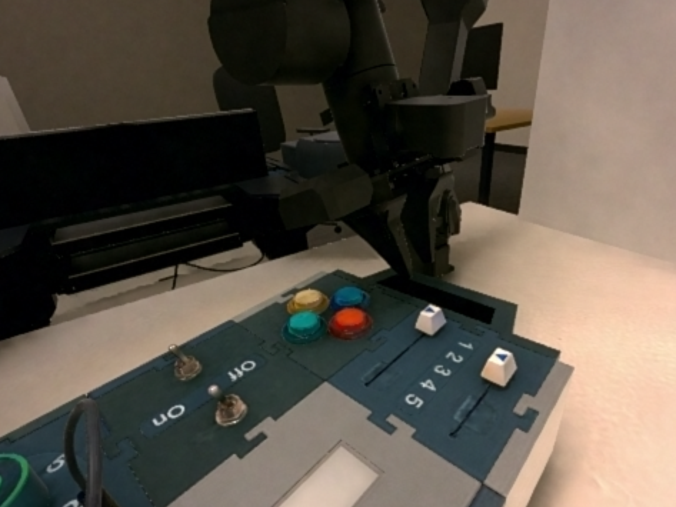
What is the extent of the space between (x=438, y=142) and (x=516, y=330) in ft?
0.801

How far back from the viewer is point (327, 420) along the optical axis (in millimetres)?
192

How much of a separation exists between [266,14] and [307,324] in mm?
182

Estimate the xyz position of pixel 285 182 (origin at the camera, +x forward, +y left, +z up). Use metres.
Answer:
(0.603, 0.083, 0.113)

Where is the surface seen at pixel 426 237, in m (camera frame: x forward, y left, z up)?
(0.315, -0.078, 0.013)

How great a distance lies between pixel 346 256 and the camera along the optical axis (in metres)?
0.580

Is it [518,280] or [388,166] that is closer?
[388,166]

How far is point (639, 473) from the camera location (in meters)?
0.227

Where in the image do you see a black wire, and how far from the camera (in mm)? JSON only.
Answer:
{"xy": [95, 477], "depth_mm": 73}

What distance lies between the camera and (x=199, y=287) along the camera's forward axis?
53.0cm

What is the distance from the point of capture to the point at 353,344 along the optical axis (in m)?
0.247

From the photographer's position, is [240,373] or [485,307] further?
[485,307]

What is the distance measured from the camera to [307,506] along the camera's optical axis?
0.154 metres

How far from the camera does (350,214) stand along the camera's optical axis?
274mm

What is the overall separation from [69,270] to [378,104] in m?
0.535

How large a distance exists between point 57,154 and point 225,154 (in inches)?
8.35

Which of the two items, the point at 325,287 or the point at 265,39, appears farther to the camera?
the point at 325,287

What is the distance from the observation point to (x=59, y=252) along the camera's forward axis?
1.734 feet
